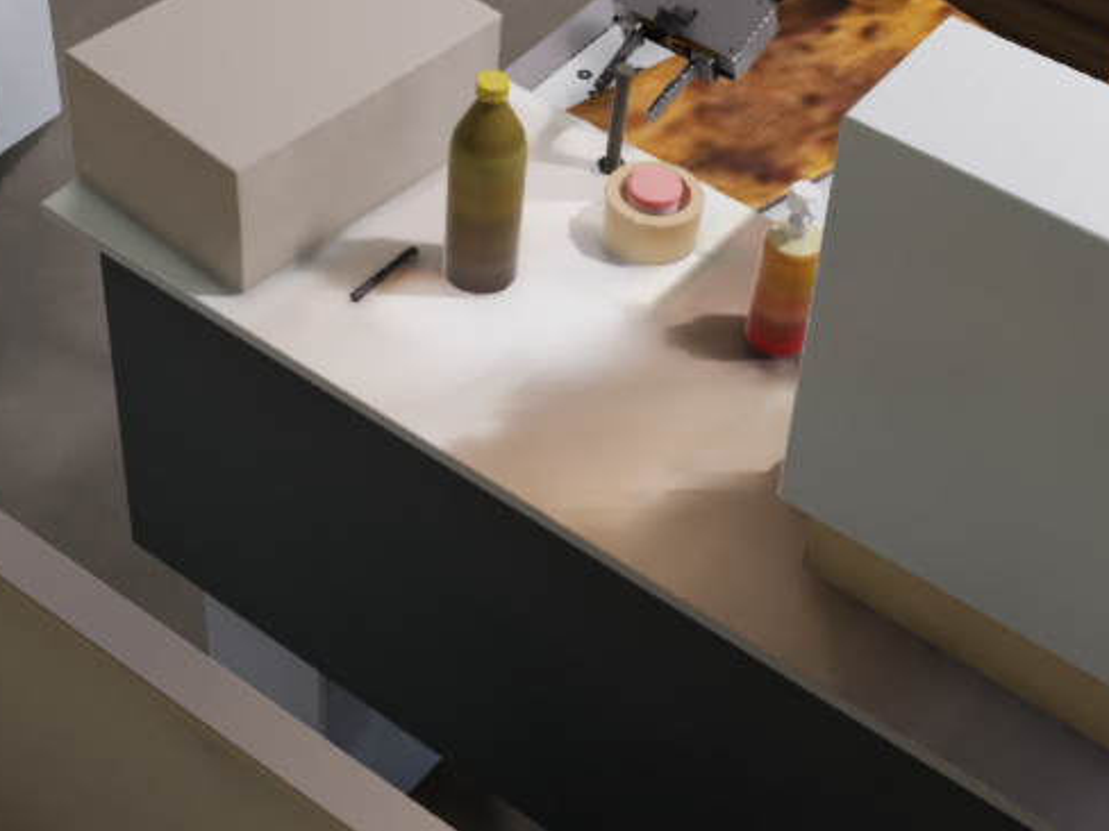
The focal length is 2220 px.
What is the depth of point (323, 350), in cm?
225.1
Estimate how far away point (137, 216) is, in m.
2.37
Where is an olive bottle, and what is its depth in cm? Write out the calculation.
Position in the image: (476, 139)
Opposite edges: (445, 194), (524, 198)
Apparent size = sqrt((524 - 445)^2 + (198 - 194)^2) = 79 px
True size: about 8.0 cm
Depth = focal length * true size / apparent size = 2220 * 8.0 / 79 = 224.8 cm
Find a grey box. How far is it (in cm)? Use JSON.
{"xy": [255, 137], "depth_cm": 222.2}
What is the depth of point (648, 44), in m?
2.82
